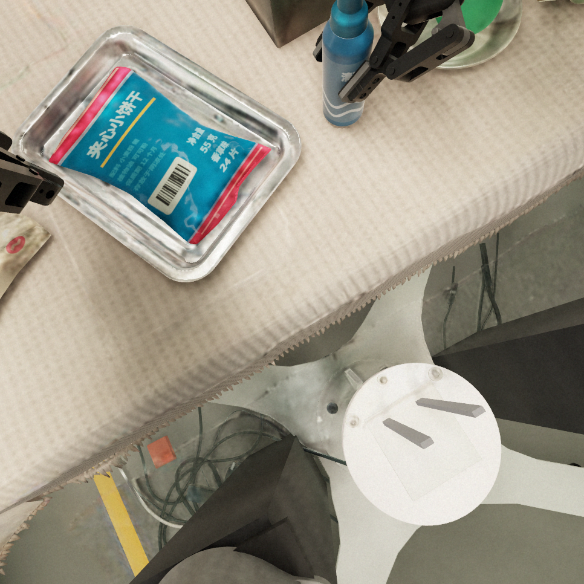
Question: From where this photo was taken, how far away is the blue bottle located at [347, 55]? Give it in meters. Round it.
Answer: Roughly 0.35 m.

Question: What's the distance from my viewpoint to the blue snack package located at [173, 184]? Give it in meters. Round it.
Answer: Approximately 0.40 m.

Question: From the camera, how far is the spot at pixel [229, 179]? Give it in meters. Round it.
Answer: Looks like 0.42 m.

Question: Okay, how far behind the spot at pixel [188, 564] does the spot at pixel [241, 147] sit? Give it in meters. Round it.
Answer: Just about 0.07 m.

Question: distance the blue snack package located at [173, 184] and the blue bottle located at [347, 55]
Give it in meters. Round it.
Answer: It comes to 0.18 m.

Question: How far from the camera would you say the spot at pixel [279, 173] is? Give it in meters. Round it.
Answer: Close to 0.42 m.

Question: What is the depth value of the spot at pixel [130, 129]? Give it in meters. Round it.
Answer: I'd say 0.41 m.

